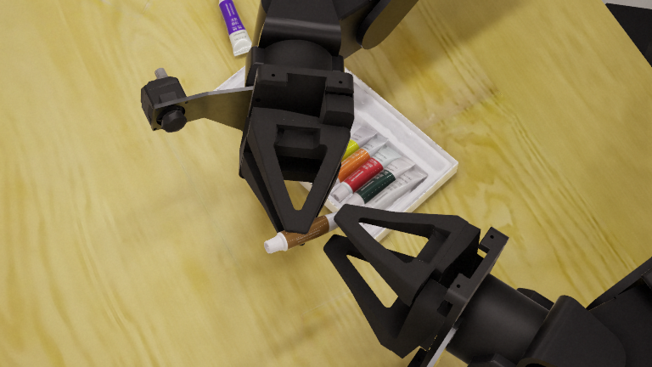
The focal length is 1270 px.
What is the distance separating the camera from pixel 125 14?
107.5 centimetres

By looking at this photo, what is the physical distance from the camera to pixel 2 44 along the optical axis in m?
1.055

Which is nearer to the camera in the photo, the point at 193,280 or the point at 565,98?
the point at 193,280

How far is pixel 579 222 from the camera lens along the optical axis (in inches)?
38.96

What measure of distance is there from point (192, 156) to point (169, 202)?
0.044 metres

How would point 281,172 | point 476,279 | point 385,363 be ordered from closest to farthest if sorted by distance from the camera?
point 476,279 → point 281,172 → point 385,363

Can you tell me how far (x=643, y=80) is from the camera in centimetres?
105.8

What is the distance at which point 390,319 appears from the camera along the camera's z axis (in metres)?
0.826

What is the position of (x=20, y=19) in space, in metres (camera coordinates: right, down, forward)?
(-0.256, -0.138, 1.069)

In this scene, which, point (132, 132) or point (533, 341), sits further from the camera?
point (132, 132)

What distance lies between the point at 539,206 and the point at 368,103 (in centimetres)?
15.9

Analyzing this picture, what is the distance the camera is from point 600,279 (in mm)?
965

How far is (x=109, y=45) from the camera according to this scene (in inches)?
41.66

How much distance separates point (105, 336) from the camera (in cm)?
92.9

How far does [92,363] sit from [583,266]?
1.228ft

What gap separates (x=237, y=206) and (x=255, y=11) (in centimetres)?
18.8

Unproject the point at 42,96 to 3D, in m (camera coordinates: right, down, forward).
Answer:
(-0.229, -0.070, 1.031)
